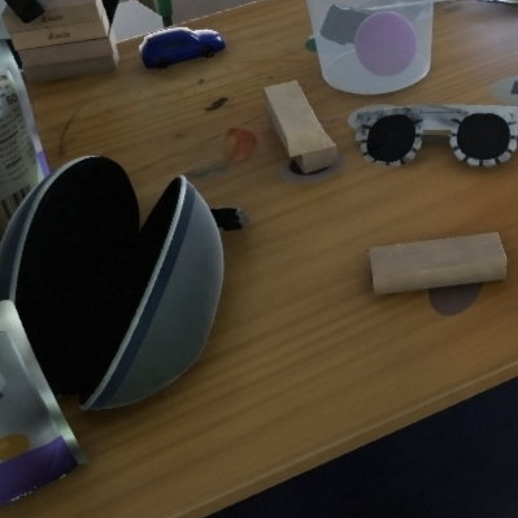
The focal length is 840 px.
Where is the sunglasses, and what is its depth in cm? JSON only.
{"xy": [468, 123], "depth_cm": 56.1}
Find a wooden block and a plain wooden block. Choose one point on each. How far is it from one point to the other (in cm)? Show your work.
Wooden block: at (449, 262), depth ≈ 46.6 cm
Plain wooden block: at (40, 74), depth ≈ 70.4 cm
Difference across the image ≈ 35.8 cm
Depth difference = 70.4 - 46.6 = 23.8 cm
Distance = √(difference across the image² + depth difference²) = √(35.8² + 23.8²) = 43.0 cm
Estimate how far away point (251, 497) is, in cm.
102.1
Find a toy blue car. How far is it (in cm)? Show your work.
Location: (165, 46)
Edge pixels: (138, 55), (220, 36)
Apparent size = √((220 - 138)² + (55 - 36)²) = 84 px
True size ≈ 7.0 cm
Distance from the camera = focal length × true size / apparent size = 840 × 7.0 / 84 = 70.0 cm
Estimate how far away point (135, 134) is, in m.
0.629
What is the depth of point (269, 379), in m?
0.433
